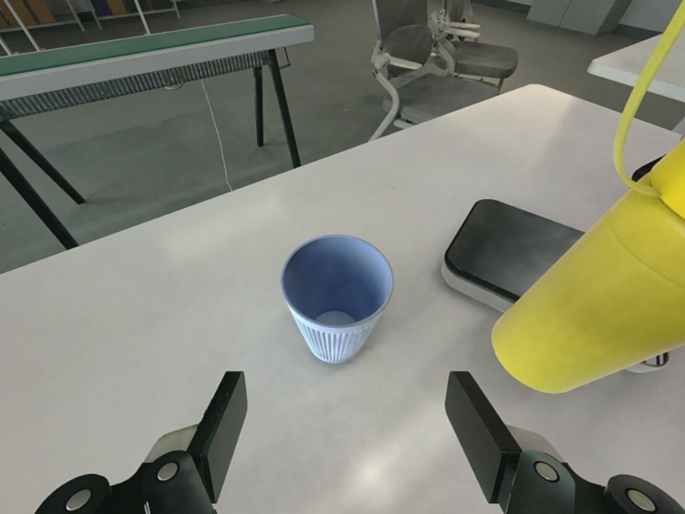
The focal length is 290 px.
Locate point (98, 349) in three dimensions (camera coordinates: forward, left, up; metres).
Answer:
(0.272, 0.242, -0.091)

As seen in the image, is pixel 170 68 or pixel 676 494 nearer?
pixel 676 494

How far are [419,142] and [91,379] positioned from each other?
1.864 ft

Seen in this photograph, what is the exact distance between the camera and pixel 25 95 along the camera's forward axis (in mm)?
869

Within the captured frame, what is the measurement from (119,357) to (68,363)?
0.152ft

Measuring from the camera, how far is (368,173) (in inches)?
18.52

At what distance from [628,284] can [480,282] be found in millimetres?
168

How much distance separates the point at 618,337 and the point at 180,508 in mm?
190

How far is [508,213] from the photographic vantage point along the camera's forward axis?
0.36m

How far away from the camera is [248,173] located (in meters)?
1.70

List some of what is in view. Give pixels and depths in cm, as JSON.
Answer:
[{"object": "blue cup", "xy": [340, 279], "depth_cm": 27.1}, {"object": "yellow squeeze bottle", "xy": [617, 322], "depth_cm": 14.2}, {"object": "chair", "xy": [439, 94], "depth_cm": 137.5}]

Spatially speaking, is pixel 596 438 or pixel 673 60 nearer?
pixel 596 438

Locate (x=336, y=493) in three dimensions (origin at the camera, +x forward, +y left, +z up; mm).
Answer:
(215, 6, -176)

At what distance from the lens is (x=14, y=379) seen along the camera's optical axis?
25.2 cm

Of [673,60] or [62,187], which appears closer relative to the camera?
[673,60]

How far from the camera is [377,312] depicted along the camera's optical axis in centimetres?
19.2

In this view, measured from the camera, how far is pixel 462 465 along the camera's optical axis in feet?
0.76

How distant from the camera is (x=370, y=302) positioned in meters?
0.26
